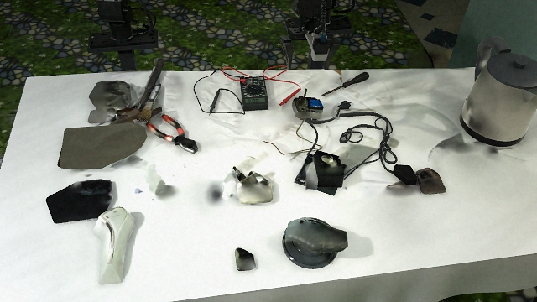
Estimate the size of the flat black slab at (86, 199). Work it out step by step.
True size ≈ 14.7 cm
Opposite edges: (47, 205), (113, 196)
Size in pixels = √((113 − 47)² + (205 − 196)²) = 67 px
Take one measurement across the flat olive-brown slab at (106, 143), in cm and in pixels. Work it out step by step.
True size ≈ 20.5 cm
Opposite edges: (60, 152), (146, 137)
Size in pixels = √((146 − 60)² + (152 − 137)²) = 87 px
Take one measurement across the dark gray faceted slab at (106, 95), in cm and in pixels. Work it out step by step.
True size ≈ 11.2 cm
Opposite edges: (89, 97), (130, 93)
Size in pixels = √((130 − 89)² + (97 − 93)²) = 41 px
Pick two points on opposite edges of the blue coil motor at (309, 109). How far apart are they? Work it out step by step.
True size ≈ 8.6 cm
Opposite edges: (295, 97), (320, 118)
Size in pixels = √((320 − 295)² + (118 − 97)²) = 33 px
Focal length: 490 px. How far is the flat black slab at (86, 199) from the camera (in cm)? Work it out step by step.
Depth = focal length × true size / size in pixels = 490 × 14.7 / 67 = 107.5 cm
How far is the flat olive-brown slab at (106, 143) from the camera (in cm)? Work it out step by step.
Depth = focal length × true size / size in pixels = 490 × 20.5 / 87 = 115.5 cm
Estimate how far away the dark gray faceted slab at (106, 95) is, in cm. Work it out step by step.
Depth = focal length × true size / size in pixels = 490 × 11.2 / 41 = 133.9 cm
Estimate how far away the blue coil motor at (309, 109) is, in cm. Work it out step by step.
Depth = focal length × true size / size in pixels = 490 × 8.6 / 33 = 127.7 cm
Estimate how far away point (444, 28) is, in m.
2.440
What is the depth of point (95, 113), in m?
1.292
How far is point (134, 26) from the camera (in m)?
2.546
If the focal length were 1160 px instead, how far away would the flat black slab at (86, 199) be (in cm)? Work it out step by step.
Depth = focal length × true size / size in pixels = 1160 × 14.7 / 67 = 254.5 cm
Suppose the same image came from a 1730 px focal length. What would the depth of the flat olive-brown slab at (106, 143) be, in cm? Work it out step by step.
Depth = focal length × true size / size in pixels = 1730 × 20.5 / 87 = 407.6 cm
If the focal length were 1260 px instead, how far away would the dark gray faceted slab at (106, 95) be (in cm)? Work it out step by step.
Depth = focal length × true size / size in pixels = 1260 × 11.2 / 41 = 344.2 cm
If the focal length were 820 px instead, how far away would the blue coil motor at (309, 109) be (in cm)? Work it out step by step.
Depth = focal length × true size / size in pixels = 820 × 8.6 / 33 = 213.7 cm
